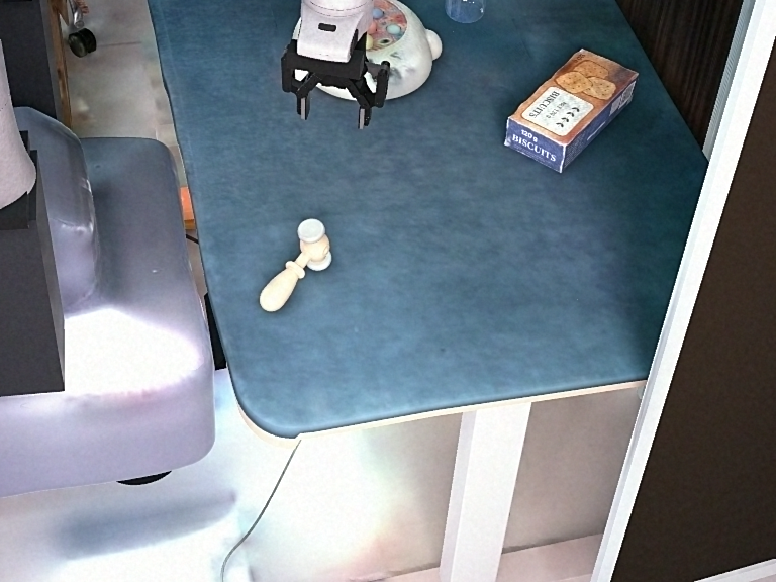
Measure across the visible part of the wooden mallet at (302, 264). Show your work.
True span ~ 11.7 cm
Opposite edges: (277, 310), (324, 227)
Span in the image = sqrt((324 - 277)**2 + (310 - 227)**2) = 95 px
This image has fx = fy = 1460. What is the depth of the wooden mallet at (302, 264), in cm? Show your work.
Depth = focal length * true span / span in the image = 1460 * 11.7 / 95 = 179.8 cm
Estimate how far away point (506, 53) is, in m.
2.204
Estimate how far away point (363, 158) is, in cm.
202.3
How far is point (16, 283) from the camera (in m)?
1.985
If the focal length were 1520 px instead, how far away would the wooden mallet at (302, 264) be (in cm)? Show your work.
Depth = focal length * true span / span in the image = 1520 * 11.7 / 95 = 187.2 cm
